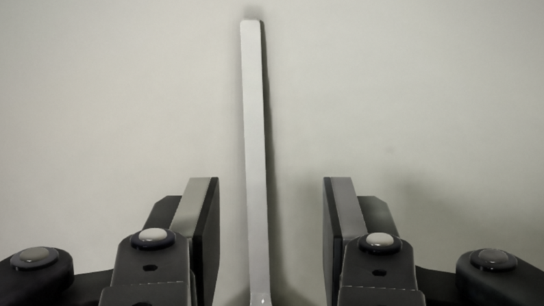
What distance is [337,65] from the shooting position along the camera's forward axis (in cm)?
21.9

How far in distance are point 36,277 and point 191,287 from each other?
26 millimetres

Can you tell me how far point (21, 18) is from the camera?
215 mm

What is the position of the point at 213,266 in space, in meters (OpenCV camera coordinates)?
(-0.012, 0.024, 0.164)

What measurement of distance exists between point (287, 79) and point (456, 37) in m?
0.05

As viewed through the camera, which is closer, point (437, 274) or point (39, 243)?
point (437, 274)

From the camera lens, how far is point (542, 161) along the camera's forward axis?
0.23m

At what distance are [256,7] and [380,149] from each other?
0.192 ft

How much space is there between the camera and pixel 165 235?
13.4cm

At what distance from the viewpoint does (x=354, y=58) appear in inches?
8.57

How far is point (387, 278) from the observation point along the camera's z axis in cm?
12.3

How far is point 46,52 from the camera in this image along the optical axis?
0.724ft

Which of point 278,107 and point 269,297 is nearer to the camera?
point 278,107

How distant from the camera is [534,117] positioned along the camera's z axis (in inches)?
8.91

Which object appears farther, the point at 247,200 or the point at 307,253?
the point at 307,253

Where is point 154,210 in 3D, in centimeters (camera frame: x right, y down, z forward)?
(-2.5, 1.2, 16.5)

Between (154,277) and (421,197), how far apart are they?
13.9 cm
